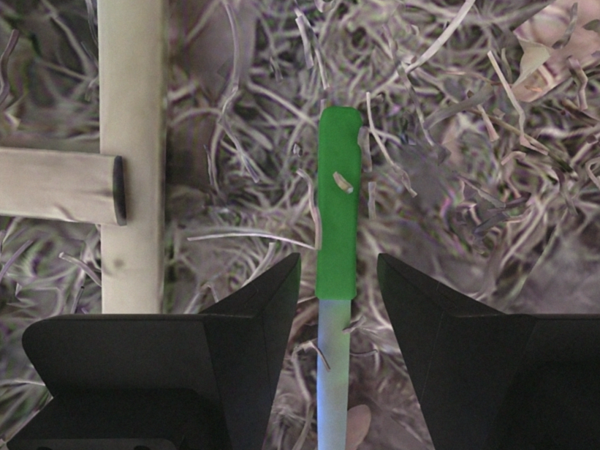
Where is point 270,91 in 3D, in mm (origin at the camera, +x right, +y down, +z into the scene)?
(-15, -84, 148)

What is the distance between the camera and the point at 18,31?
5.59 inches

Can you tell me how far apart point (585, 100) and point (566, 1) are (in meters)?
0.052

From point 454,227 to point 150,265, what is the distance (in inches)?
6.45

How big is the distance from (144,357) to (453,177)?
5.78 inches

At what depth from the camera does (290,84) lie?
0.150m

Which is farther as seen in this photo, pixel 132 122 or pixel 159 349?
pixel 132 122

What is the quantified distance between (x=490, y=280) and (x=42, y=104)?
10.59 inches

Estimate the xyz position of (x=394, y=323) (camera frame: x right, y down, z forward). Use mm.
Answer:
(39, 39, 84)

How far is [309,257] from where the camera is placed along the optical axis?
143 mm

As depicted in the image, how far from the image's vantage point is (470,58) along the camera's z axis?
0.121m

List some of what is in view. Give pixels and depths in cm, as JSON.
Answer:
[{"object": "knife", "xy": [333, 411], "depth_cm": 13.3}, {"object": "dry leaf", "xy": [540, 72], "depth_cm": 10.4}, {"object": "thin pale strand", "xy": [218, 234], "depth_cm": 13.5}]

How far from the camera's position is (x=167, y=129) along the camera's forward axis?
146 millimetres

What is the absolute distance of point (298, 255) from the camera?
0.337ft

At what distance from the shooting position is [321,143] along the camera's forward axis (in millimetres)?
119

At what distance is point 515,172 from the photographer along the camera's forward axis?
0.119m

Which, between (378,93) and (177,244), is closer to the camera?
(378,93)

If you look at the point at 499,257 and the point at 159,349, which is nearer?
the point at 159,349
